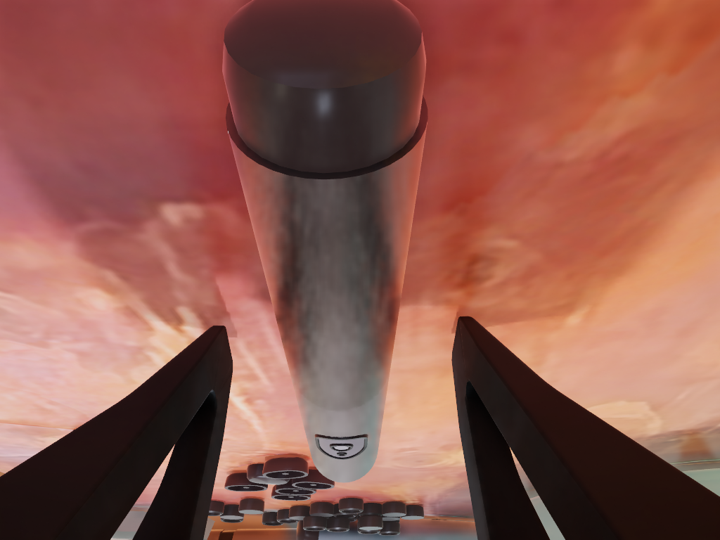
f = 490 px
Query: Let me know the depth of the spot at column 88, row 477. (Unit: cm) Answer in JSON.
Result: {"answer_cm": 6.1}
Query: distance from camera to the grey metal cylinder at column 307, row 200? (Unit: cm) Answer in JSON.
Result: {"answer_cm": 5.1}
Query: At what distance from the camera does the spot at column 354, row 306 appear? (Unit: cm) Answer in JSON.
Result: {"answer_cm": 6.9}
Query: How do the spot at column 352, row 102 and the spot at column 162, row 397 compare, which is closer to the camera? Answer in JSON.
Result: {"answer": "spot at column 352, row 102"}
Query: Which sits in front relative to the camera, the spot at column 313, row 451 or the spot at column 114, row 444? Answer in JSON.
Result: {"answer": "spot at column 114, row 444"}
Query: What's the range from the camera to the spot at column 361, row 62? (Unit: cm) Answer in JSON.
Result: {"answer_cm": 4.3}
